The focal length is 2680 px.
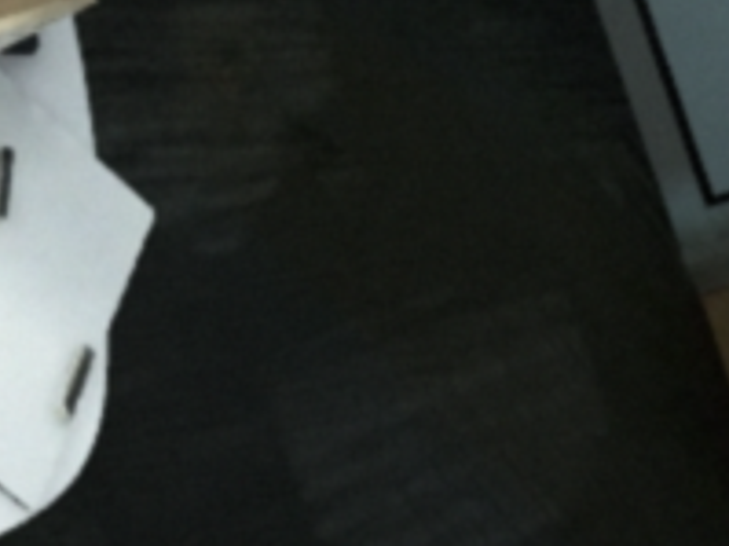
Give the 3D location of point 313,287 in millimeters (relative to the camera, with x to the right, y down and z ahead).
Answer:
(-67, 19, 3506)

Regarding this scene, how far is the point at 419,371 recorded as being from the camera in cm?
361.6

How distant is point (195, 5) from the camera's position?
3.478m

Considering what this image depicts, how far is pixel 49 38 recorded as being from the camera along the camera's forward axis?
7.192ft

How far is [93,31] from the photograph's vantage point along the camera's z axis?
3.331 meters

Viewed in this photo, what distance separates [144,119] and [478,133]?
2.128 feet

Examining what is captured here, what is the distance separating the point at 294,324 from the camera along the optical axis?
136.36 inches

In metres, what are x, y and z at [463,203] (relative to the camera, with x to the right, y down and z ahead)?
(0.138, -0.098, 3.774)

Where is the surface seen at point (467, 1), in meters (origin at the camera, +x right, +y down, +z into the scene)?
(0.148, -0.393, 3.896)

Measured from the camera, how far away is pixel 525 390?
3.769 meters

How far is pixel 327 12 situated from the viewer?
12.027ft

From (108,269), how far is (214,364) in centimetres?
117.6

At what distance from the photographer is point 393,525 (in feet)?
11.495

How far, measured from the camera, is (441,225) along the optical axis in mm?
3727

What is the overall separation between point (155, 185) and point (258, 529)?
1.465ft
